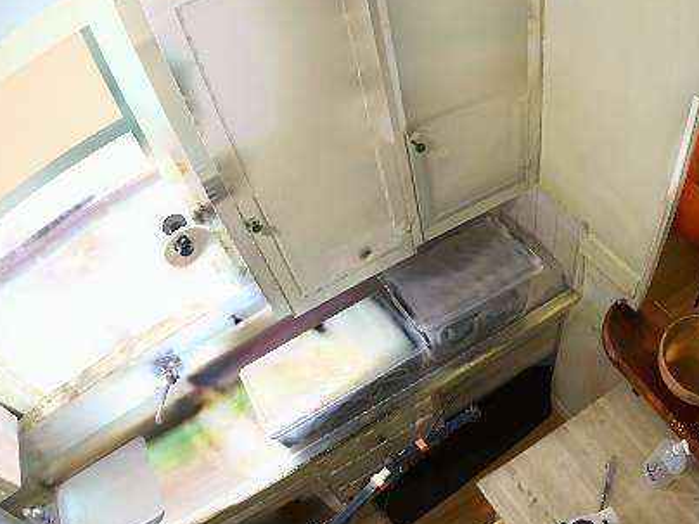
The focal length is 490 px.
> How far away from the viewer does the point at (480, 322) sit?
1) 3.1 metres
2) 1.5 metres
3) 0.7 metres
2
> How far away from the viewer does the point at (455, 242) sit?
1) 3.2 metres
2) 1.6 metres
2
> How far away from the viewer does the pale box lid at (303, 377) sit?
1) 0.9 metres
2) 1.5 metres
2
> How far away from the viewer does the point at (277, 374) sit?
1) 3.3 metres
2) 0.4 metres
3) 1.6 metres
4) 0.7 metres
3
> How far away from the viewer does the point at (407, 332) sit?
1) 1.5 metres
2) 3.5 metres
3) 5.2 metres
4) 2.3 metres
1
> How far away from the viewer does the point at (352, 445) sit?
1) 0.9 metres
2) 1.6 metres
2
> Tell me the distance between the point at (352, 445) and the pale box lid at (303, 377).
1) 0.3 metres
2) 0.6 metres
1
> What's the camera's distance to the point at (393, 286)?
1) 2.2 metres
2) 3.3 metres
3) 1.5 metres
3
